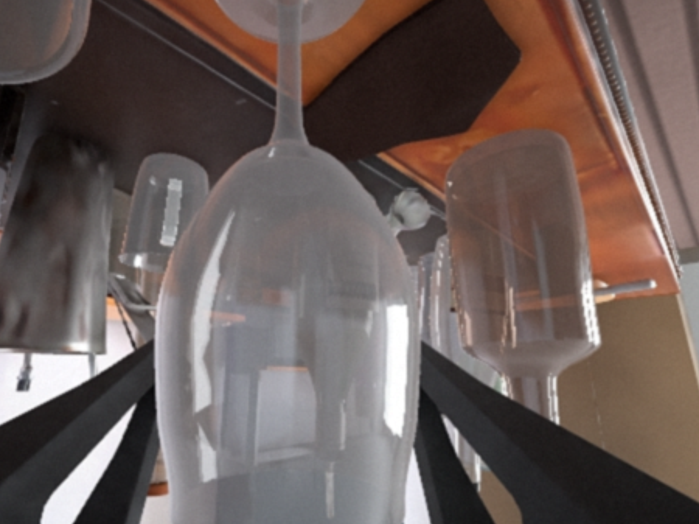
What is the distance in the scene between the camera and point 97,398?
64mm

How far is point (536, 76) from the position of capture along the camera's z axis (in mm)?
240

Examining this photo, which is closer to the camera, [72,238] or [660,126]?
[72,238]

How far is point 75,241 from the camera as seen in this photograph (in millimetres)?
237

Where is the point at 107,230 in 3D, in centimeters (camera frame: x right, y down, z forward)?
(-20.7, -2.5, 27.2)

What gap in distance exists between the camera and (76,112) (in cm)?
23.7

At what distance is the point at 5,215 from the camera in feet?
1.26

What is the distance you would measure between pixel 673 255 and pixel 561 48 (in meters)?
0.63

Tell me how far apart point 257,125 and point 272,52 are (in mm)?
68

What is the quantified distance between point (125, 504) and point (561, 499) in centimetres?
9.2

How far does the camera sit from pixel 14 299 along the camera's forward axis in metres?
0.20

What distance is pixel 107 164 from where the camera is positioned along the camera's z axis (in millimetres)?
281

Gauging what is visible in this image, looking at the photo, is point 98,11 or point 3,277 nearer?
point 98,11

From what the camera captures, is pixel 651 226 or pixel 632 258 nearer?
pixel 651 226

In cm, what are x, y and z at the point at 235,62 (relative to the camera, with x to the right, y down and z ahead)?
(-7.0, -11.4, 20.6)

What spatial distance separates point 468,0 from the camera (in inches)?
7.22

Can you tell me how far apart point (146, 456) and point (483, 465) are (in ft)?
1.89

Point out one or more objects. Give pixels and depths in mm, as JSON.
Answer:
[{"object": "clear stemmed wine glass", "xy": [239, 296], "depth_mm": 73}, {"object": "clear glass bottle", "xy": [528, 305], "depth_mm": 247}, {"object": "steel mixing tin", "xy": [38, 254], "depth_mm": 218}, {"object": "flat dark brown mat", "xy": [354, 111], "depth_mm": 243}]
